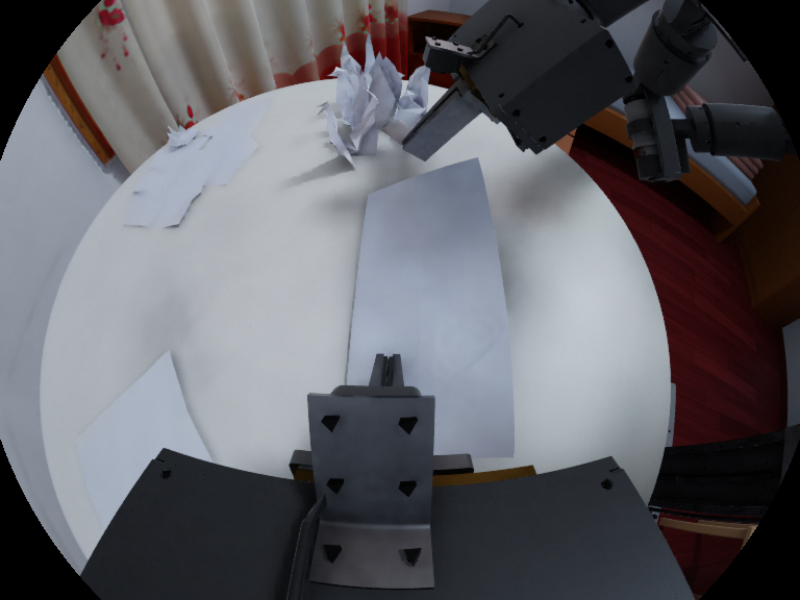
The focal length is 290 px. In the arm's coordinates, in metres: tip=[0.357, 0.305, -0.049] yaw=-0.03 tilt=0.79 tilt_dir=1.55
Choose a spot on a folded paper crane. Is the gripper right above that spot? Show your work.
Folded paper crane: at (407, 110)
Going straight down, the gripper lands at: (389, 377)
Gap right in the image ≈ 0.014 m
Gap up in the image ≈ 0.274 m
Image right, in the arm's axes = (cos(yaw), sin(yaw)) = (cos(-0.03), sin(-0.03)) = (1.000, -0.030)
Image up, in the arm's axes = (-sin(yaw), cos(yaw)) = (0.030, 1.000)
Move = gap right × image right + gap up × image up = 0.014 × (1.000, -0.030) + 0.274 × (0.030, 1.000) = (0.022, 0.274) m
Goal = tip + move = (0.357, 0.305) + (0.022, 0.274) = (0.379, 0.579) m
Distance to move = √(0.022² + 0.274²) = 0.275 m
Lined up (within 0.02 m)? 0.275 ≥ 0.02, so no
